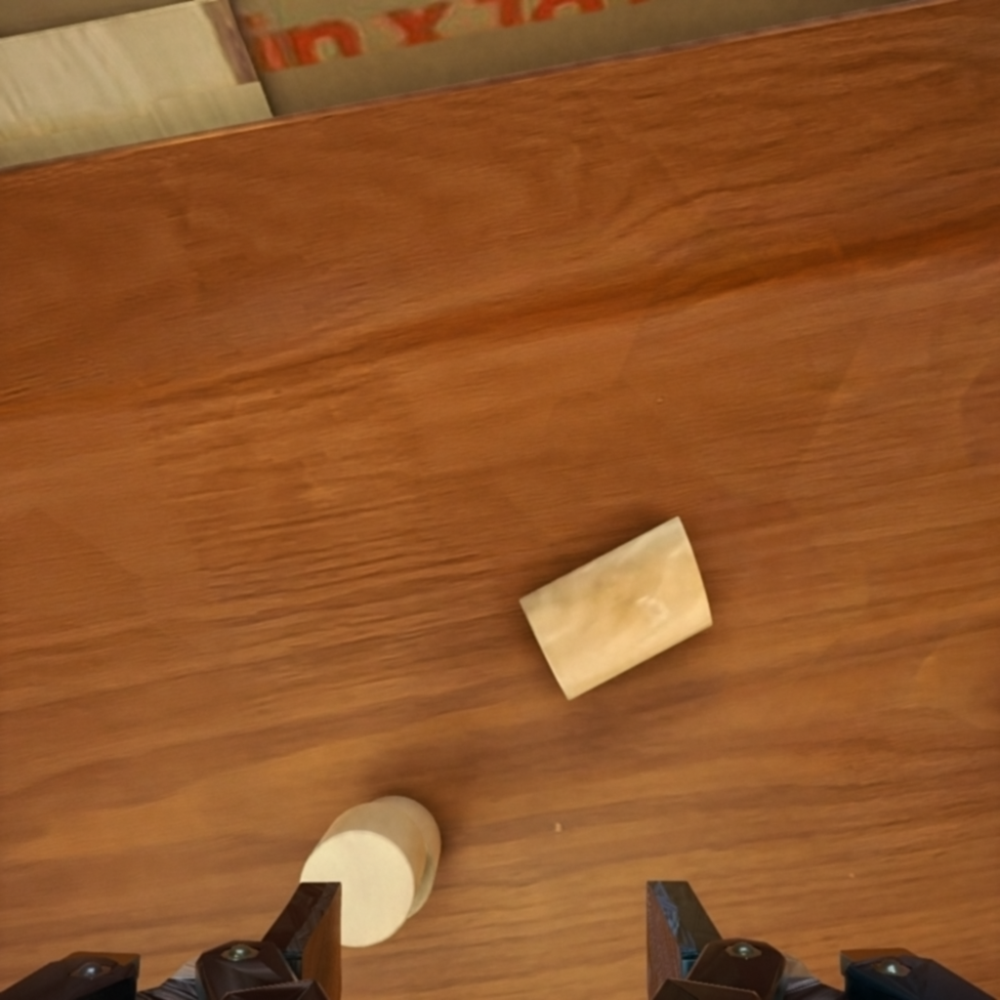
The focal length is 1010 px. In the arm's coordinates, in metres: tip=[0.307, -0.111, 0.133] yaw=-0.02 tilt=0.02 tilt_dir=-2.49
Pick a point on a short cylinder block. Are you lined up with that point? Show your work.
Short cylinder block: at (364, 834)
Spot straight below the gripper: (504, 784)
Error right in the picture ≈ -0.034 m
Error up in the picture ≈ 0.001 m
Picture right, in the arm's axes = (cos(yaw), sin(yaw)) = (cos(-0.02), sin(-0.02)) = (1.000, -0.020)
Picture up, in the arm's axes = (-sin(yaw), cos(yaw)) = (0.020, 1.000)
Move = error right · picture right + error up · picture up = -0.034 · (1.000, -0.020) + 0.001 · (0.020, 1.000) = (-0.034, 0.002) m
Target = tip + move = (0.307, -0.111) + (-0.034, 0.002) = (0.273, -0.109) m
Distance to move = √((-0.034)² + 0.002²) = 0.034 m
Lined up (within 0.02 m)? 0.034 ≥ 0.02, so no
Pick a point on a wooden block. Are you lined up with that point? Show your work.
Wooden block: at (638, 624)
Spot straight below the gripper: (504, 784)
Error right in the picture ≈ 0.037 m
Error up in the picture ≈ 0.051 m
Picture right, in the arm's axes = (cos(yaw), sin(yaw)) = (cos(-0.02), sin(-0.02)) = (1.000, -0.020)
Picture up, in the arm's axes = (-sin(yaw), cos(yaw)) = (0.020, 1.000)
Move = error right · picture right + error up · picture up = 0.037 · (1.000, -0.020) + 0.051 · (0.020, 1.000) = (0.038, 0.050) m
Target = tip + move = (0.307, -0.111) + (0.038, 0.050) = (0.345, -0.061) m
Distance to move = √(0.038² + 0.050²) = 0.063 m
Lined up (within 0.02 m)? 0.063 ≥ 0.02, so no
